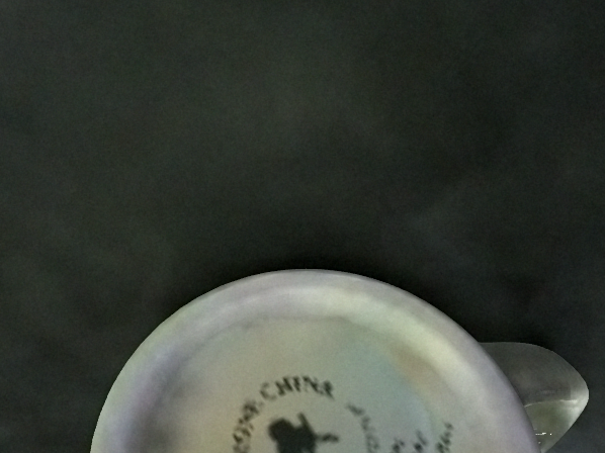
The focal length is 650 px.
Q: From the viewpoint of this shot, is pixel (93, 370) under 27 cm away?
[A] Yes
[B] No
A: [A]
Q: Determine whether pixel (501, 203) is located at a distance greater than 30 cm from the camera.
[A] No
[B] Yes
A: [A]
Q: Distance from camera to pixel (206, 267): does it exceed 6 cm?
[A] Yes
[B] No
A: [A]
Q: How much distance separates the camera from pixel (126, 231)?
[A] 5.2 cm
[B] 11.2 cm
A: [B]
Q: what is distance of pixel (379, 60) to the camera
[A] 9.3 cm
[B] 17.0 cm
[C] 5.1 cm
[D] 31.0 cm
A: [A]
